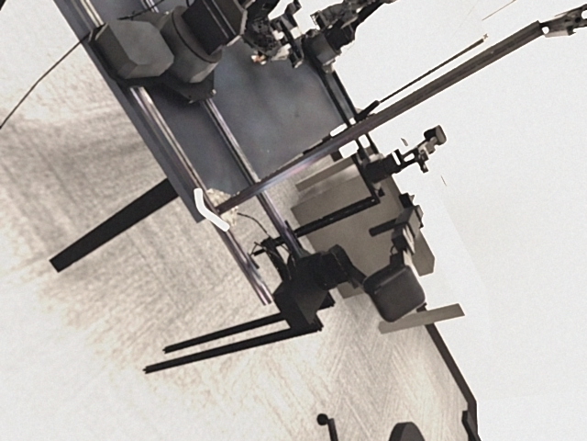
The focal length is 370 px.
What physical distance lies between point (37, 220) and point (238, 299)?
2.892ft

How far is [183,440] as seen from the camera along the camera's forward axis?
129.9 cm

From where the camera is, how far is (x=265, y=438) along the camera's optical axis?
62.34 inches

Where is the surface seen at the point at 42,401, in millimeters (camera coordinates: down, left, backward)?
(500, 696, -1024)

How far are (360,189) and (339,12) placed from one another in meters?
1.158

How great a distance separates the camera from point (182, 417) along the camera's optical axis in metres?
1.324

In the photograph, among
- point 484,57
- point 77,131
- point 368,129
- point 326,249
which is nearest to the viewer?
point 484,57

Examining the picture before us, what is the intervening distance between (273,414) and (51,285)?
108.0cm

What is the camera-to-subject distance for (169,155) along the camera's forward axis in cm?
70.8

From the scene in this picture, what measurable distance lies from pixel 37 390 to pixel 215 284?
0.764 m

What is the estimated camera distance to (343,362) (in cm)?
226.3

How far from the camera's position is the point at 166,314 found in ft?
4.671

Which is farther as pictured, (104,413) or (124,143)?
(124,143)

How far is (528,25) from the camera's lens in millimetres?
432

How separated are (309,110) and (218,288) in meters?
0.882

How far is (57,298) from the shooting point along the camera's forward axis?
3.759 ft

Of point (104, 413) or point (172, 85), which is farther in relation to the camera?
point (104, 413)

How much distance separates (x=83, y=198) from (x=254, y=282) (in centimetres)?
90.7

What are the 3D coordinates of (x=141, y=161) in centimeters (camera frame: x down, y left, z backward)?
(-25.6, 65.7, -159.8)

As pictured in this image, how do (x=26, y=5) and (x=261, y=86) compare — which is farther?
(x=26, y=5)

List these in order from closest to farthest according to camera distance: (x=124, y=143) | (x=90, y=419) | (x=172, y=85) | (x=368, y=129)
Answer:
1. (x=368, y=129)
2. (x=172, y=85)
3. (x=90, y=419)
4. (x=124, y=143)

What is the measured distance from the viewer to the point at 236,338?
165.6cm

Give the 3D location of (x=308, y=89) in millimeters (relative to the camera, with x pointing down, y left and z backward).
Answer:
(-498, -58, -1406)
